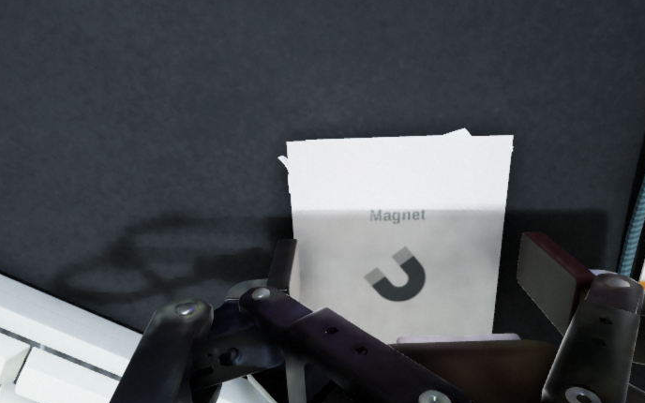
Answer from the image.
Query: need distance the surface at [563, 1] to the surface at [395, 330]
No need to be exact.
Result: 6 inches
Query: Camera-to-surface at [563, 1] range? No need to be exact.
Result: 6 inches
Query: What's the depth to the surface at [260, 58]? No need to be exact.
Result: 6 inches
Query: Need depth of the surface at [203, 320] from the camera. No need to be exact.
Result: 4 inches
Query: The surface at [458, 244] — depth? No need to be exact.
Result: 6 inches
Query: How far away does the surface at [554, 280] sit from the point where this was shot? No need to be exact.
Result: 5 inches
